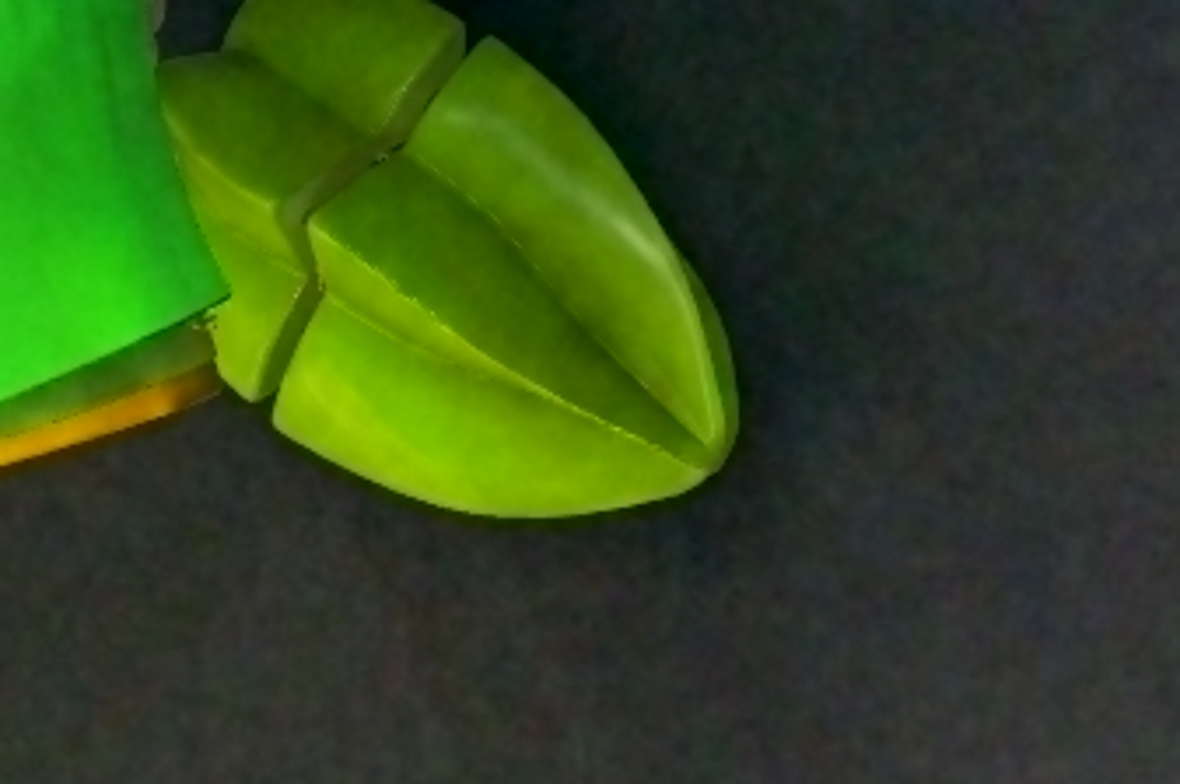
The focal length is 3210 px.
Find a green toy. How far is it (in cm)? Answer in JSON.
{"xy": [435, 376], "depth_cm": 36.1}
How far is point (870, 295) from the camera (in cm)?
37.2
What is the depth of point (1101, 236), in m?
0.36
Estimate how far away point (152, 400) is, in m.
0.15
